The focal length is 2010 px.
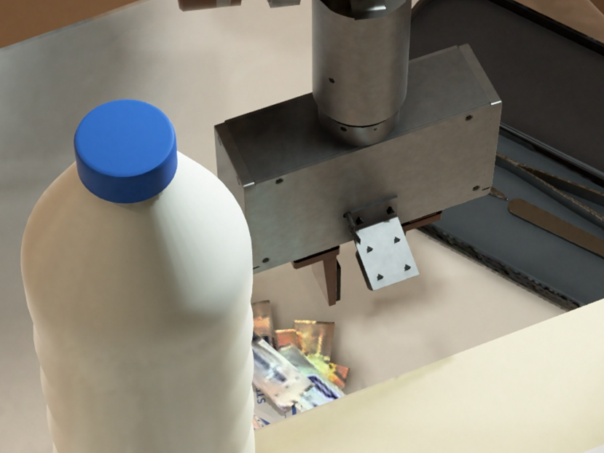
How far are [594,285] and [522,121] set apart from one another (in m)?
0.13

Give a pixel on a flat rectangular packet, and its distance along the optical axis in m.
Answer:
(316, 342), 1.180 m

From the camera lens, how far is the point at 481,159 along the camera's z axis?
1077mm

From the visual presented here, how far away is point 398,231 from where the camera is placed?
1.08m

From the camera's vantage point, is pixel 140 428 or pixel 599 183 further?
pixel 599 183

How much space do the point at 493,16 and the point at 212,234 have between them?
702 mm

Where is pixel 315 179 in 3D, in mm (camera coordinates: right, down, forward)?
(7, -24, 1029)

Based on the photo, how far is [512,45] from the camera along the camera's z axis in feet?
4.30

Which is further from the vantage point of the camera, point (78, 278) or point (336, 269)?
point (336, 269)

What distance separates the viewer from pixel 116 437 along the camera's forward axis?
2.327 feet

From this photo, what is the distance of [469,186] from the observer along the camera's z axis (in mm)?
1094

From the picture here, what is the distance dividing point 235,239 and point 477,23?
0.68 meters

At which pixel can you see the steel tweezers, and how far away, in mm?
[546,181], 1247 mm

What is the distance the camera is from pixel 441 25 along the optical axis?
1322mm

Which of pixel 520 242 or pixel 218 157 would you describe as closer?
pixel 218 157

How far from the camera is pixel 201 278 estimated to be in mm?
654

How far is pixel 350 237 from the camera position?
1088 mm

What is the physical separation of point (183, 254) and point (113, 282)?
0.02m

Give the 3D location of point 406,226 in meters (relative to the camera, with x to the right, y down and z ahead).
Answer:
(0.058, 0.000, 1.108)

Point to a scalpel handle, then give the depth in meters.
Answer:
(591, 243), 1.219 meters
